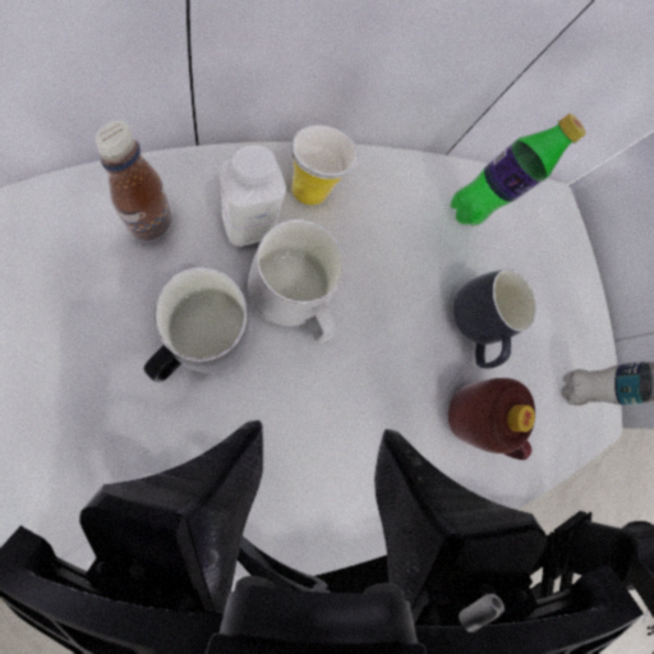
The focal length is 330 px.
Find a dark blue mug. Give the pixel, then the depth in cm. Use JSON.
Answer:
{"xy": [496, 293], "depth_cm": 43.5}

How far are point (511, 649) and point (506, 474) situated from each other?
48.9 centimetres

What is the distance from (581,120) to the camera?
372 millimetres

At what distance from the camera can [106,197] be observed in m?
0.342

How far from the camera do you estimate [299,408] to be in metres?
0.361

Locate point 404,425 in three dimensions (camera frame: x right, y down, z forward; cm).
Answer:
(9.5, 12.1, 38.8)

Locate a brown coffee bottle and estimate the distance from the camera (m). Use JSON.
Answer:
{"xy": [146, 212], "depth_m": 0.287}

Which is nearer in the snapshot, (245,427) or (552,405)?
(245,427)

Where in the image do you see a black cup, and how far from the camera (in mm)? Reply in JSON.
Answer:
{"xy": [198, 300], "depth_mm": 338}

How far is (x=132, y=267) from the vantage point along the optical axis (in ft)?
1.112

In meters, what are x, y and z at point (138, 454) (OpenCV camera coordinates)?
(-0.206, 0.139, 0.307)

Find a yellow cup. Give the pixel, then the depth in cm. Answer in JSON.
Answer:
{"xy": [323, 141], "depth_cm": 35.4}

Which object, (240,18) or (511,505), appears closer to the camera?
(240,18)

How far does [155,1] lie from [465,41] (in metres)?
0.327

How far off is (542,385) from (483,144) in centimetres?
41.5

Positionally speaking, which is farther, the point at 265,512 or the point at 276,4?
the point at 265,512

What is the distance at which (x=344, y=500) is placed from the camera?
354mm

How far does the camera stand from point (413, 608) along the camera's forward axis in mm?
54

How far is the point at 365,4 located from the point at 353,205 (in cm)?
25.8

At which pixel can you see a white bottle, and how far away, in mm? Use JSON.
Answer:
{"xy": [247, 208], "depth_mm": 291}

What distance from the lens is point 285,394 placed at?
1.182ft

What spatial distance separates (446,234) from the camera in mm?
456

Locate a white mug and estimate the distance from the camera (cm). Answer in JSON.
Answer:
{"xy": [281, 267], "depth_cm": 37.4}
